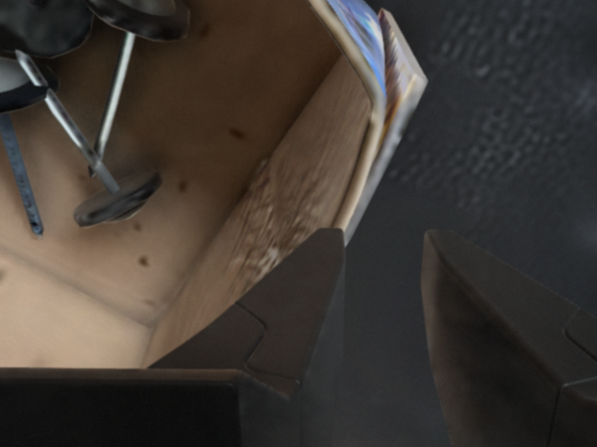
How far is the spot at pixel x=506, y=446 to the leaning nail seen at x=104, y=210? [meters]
0.132 meters
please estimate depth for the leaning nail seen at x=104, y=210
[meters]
0.179 meters
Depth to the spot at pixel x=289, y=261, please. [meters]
0.091 meters
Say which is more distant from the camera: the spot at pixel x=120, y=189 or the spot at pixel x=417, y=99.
The spot at pixel x=120, y=189
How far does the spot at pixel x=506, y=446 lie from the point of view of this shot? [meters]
0.071 meters
